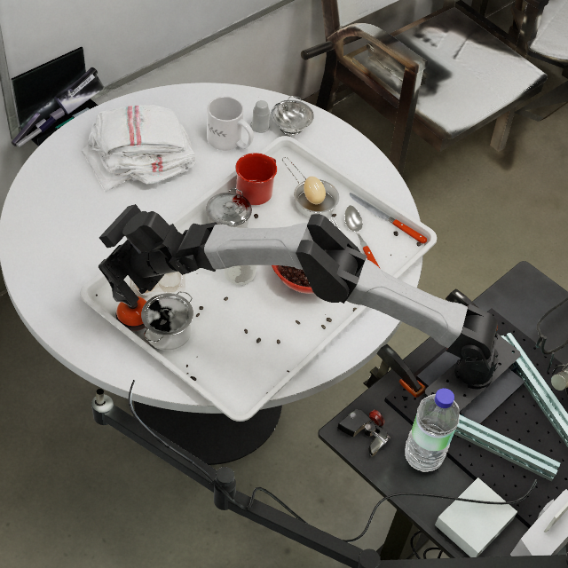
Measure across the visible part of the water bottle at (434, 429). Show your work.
Physical size ≈ 6.7 cm
Endpoints: (413, 422), (452, 436)
Apparent size = √((452 − 413)² + (436 − 422)²) = 41 px
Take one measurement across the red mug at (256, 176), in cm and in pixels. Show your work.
Physical size ≈ 11.4 cm
Endpoints: (256, 152), (256, 205)
Apparent size = 205 − 152 = 53 px
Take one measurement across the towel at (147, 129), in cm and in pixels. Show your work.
Physical size ≈ 20.3 cm
Endpoints: (89, 134), (180, 127)
Apparent size = √((180 − 89)² + (134 − 127)²) = 91 px
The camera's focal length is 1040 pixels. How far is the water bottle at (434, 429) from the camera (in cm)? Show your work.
Distance = focal length × physical size / apparent size = 1040 × 6.7 / 41 = 170.0 cm
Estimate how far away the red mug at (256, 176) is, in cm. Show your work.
Distance = focal length × physical size / apparent size = 1040 × 11.4 / 53 = 223.7 cm
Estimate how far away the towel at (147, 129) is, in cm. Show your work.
Distance = focal length × physical size / apparent size = 1040 × 20.3 / 91 = 232.0 cm
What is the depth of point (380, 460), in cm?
178.0
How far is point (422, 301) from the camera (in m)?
1.744
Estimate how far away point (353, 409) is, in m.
1.838
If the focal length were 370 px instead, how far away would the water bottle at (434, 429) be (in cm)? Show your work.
Distance = focal length × physical size / apparent size = 370 × 6.7 / 41 = 60.5 cm
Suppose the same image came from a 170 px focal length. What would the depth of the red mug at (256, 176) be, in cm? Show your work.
Distance = focal length × physical size / apparent size = 170 × 11.4 / 53 = 36.6 cm
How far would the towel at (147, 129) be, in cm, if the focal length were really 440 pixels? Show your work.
Distance = focal length × physical size / apparent size = 440 × 20.3 / 91 = 98.2 cm
